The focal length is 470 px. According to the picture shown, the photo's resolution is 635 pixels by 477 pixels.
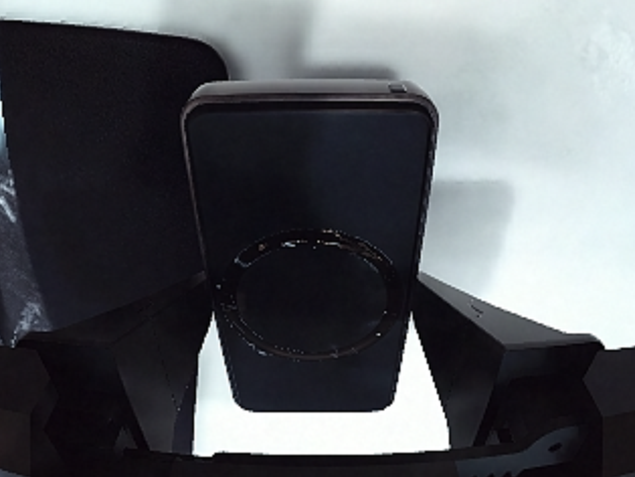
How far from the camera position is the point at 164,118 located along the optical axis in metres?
0.158

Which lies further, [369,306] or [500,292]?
[500,292]

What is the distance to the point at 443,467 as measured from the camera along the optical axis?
7.1 cm

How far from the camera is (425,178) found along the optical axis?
128 millimetres

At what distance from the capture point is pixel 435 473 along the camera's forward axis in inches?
2.76

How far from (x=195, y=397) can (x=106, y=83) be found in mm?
182

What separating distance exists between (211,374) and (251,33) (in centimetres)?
18.3

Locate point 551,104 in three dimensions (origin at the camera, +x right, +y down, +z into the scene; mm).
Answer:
(88, -50, 158)

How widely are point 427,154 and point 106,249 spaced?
0.472 feet

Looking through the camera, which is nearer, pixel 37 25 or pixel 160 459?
pixel 160 459

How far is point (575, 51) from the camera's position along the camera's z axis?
14.5cm

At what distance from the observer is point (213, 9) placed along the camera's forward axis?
139 millimetres

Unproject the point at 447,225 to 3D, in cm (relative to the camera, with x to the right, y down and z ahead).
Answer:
(5.4, -0.5, 19.1)

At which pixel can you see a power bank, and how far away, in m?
[318,261], 0.145 m

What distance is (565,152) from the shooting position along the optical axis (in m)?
0.170

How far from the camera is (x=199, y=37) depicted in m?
0.145

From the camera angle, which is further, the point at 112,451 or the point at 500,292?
the point at 500,292

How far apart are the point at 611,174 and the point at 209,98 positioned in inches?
6.57
